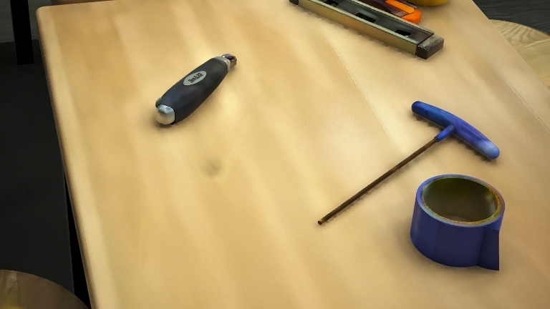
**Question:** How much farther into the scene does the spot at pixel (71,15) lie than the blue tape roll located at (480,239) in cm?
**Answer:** 38.1

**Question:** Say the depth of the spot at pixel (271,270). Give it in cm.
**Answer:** 103.3

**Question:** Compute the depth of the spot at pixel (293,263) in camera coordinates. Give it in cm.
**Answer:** 104.3

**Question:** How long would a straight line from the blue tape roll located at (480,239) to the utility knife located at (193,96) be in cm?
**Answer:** 38.1

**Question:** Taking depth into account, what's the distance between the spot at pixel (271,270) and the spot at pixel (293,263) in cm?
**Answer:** 2.4

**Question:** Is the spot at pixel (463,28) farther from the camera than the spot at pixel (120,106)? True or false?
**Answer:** true

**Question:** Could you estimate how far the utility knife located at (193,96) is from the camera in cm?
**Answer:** 122.7

